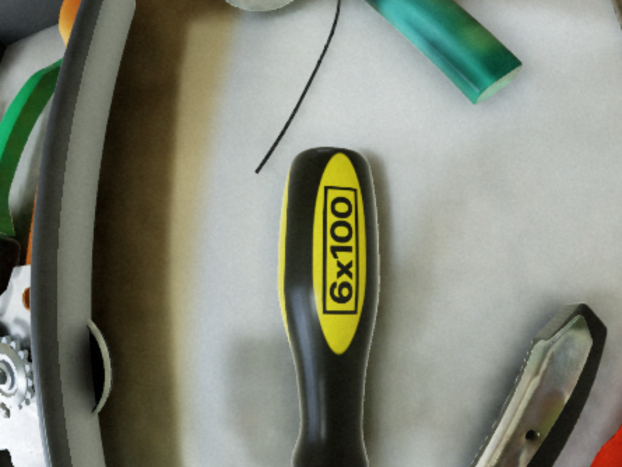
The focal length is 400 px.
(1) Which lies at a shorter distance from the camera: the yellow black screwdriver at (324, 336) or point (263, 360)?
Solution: The yellow black screwdriver at (324, 336).
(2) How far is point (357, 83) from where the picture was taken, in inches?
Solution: 5.4 inches.
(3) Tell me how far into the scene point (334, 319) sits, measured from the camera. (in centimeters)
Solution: 9.7 centimeters.
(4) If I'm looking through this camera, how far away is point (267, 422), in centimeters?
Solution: 11.8 centimeters.
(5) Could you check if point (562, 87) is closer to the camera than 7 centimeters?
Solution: No.
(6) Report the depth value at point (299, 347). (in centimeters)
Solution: 10.0 centimeters.
